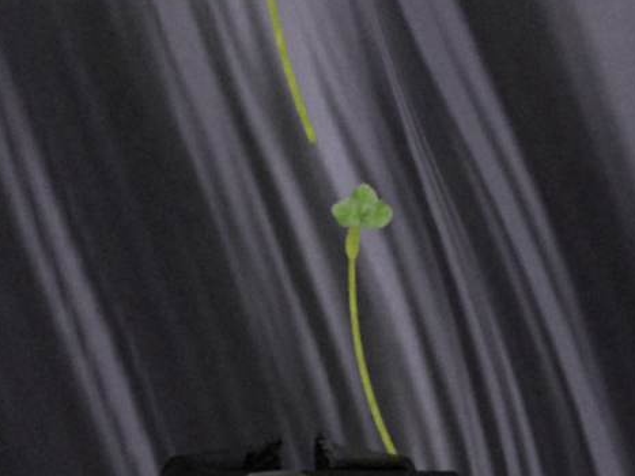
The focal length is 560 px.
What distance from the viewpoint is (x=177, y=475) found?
126 millimetres

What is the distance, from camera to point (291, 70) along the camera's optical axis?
27.5cm

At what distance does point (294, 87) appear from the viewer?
275 mm

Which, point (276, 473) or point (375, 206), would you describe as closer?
point (276, 473)

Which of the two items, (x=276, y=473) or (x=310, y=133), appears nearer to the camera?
(x=276, y=473)

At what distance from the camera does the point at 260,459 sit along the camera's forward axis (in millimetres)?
149

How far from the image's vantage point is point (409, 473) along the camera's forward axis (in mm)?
126

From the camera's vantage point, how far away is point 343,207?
10.92 inches

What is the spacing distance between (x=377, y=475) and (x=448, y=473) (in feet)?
0.053

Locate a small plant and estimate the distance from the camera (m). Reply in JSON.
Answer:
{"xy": [363, 197], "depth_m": 0.280}

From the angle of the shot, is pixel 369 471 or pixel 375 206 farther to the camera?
pixel 375 206

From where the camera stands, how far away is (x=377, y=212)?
11.15 inches

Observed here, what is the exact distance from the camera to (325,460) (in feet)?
0.450

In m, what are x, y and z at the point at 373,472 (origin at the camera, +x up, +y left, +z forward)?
(-0.053, -0.013, 0.127)

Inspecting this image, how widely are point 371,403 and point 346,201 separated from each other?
11.1 cm

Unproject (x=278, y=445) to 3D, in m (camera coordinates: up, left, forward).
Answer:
(-0.070, 0.013, 0.189)

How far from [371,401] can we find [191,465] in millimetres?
185

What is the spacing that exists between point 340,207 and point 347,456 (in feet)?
0.514
